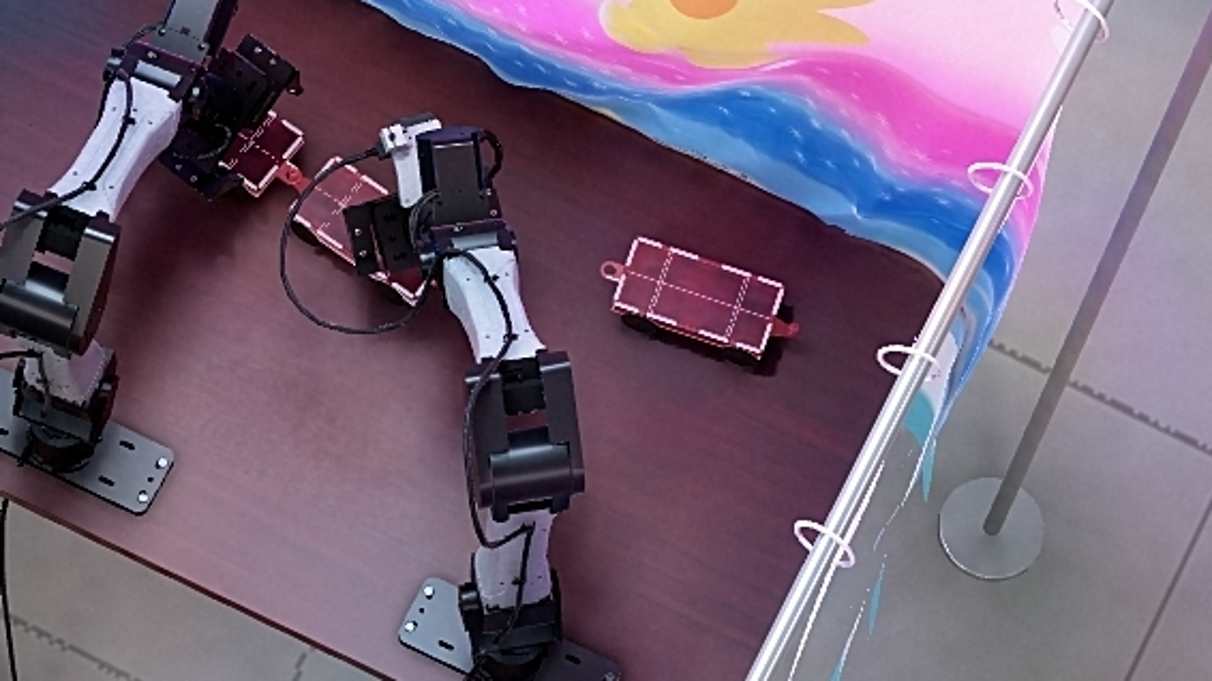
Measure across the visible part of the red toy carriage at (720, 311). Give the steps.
Physical span ~ 19.5 cm
Edges: (599, 271), (795, 336)
Span in pixels = sqrt((795 - 599)**2 + (336 - 271)**2) = 206 px
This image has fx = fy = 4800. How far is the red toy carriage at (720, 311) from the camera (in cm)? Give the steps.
Depth = focal length * physical span / span in pixels = 4800 * 19.5 / 206 = 454.4 cm
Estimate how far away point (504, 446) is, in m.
4.051
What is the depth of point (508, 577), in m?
4.221
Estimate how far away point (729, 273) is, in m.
4.541
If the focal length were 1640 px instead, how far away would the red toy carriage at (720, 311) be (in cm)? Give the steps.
Depth = focal length * physical span / span in pixels = 1640 * 19.5 / 206 = 155.2 cm
